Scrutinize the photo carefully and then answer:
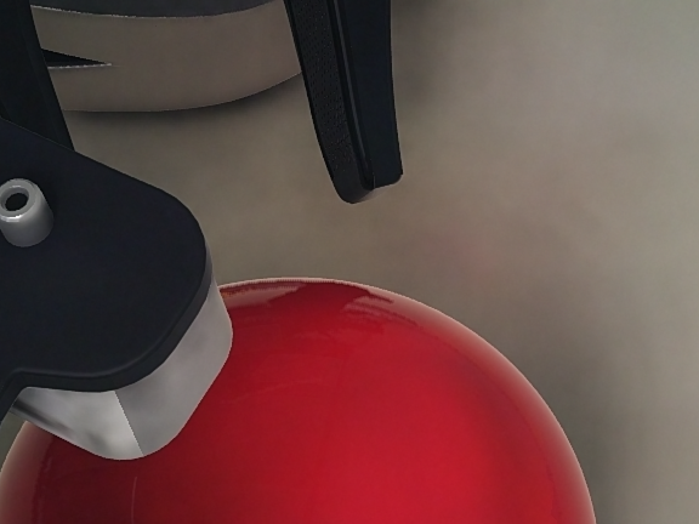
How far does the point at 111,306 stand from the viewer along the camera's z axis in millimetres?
387

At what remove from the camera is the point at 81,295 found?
38.8 centimetres

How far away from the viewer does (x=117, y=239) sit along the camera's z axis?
0.391 m

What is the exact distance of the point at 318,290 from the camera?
1.779 feet

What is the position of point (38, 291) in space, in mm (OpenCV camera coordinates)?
(-33, 3, 389)

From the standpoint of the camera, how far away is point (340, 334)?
0.530 metres

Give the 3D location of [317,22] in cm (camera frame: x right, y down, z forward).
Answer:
(-0.5, -3.8, 58.9)

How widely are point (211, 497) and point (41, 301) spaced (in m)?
0.127

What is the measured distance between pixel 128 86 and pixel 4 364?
275 millimetres

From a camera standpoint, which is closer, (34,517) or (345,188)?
(34,517)

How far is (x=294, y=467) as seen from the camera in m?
0.512

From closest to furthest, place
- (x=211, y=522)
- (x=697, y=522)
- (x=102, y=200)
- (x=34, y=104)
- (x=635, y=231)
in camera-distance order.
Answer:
(x=102, y=200) < (x=211, y=522) < (x=34, y=104) < (x=697, y=522) < (x=635, y=231)

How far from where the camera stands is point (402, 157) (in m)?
0.658

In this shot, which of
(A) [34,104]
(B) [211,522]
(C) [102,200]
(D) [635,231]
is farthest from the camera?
(D) [635,231]

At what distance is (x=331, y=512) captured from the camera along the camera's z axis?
510 mm

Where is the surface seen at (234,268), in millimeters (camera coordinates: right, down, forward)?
(-20, 1, 640)

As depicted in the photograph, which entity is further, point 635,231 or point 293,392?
point 635,231

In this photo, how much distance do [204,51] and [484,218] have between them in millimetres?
58

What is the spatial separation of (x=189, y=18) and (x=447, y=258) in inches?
2.44

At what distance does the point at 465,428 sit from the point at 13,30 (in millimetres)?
99

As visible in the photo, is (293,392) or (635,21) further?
(635,21)

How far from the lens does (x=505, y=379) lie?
53.9 cm

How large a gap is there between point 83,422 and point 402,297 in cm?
15.3
